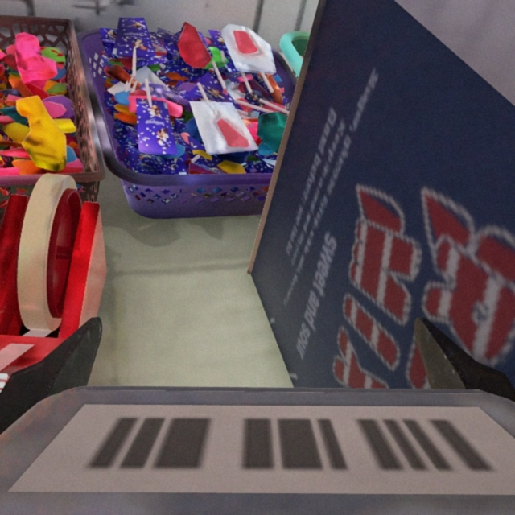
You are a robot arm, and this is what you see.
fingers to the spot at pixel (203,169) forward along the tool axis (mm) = 273
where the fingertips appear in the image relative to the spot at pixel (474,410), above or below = above
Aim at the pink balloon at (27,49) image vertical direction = up
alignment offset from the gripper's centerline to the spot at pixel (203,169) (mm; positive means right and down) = [-47, 52]
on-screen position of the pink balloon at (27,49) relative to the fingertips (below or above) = above
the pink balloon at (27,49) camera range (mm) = 467
